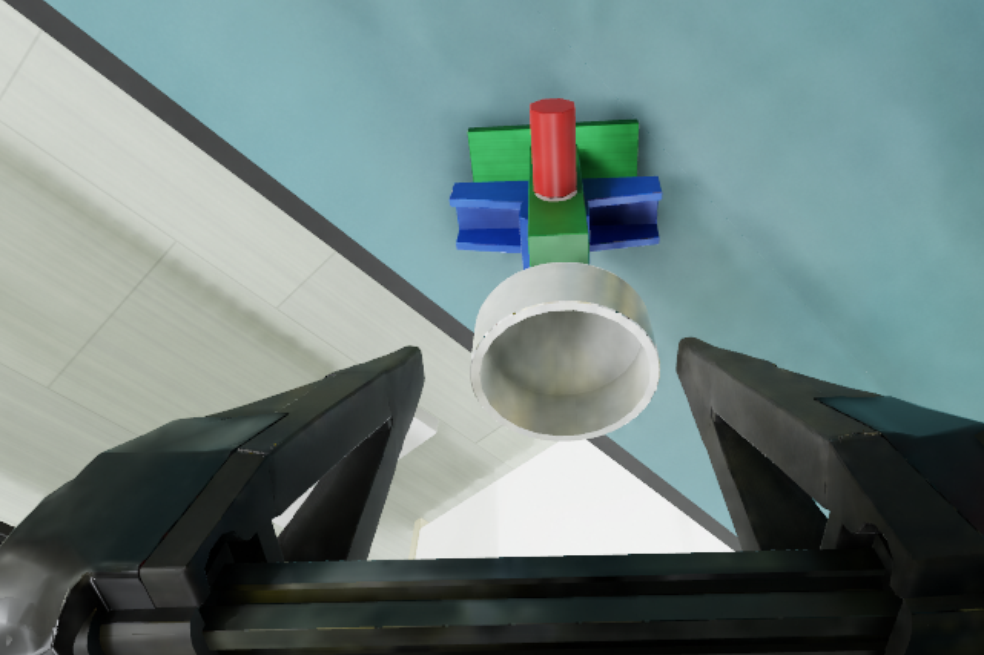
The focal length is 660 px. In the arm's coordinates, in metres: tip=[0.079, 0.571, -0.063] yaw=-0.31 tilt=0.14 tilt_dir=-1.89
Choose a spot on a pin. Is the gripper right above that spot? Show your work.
Pin: at (548, 166)
Where the gripper would land: (548, 294)
Offset right in the picture ~ 0.001 m
Offset up in the picture ~ 0.029 m
Picture right, in the arm's axes = (cos(yaw), sin(yaw)) = (cos(-0.31), sin(-0.31)) = (0.952, -0.305)
Picture up, in the arm's axes = (-sin(yaw), cos(yaw)) = (0.305, 0.952)
Move = offset right * picture right + offset up * picture up = 0.001 * (0.952, -0.305) + 0.029 * (0.305, 0.952) = (0.010, 0.027) m
Target = tip + move = (0.079, 0.571) + (0.010, 0.027) = (0.089, 0.598) m
Length of the move = sqrt(0.010**2 + 0.027**2) = 0.029 m
Lined up (within 0.02 m)? 0.029 >= 0.02, so no
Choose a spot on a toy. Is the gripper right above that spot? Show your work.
Toy: at (536, 367)
Where the gripper would land: (548, 294)
Offset right in the picture ~ -0.004 m
Offset up in the picture ~ -0.014 m
Picture right, in the arm's axes = (cos(yaw), sin(yaw)) = (cos(-0.31), sin(-0.31)) = (0.952, -0.305)
Picture up, in the arm's axes = (-sin(yaw), cos(yaw)) = (0.305, 0.952)
Move = offset right * picture right + offset up * picture up = -0.004 * (0.952, -0.305) + (-0.014) * (0.305, 0.952) = (-0.008, -0.012) m
Target = tip + move = (0.079, 0.571) + (-0.008, -0.012) = (0.071, 0.559) m
Length of the move = sqrt((-0.008)**2 + (-0.012)**2) = 0.014 m
Lined up (within 0.02 m)? 0.014 < 0.02, so yes
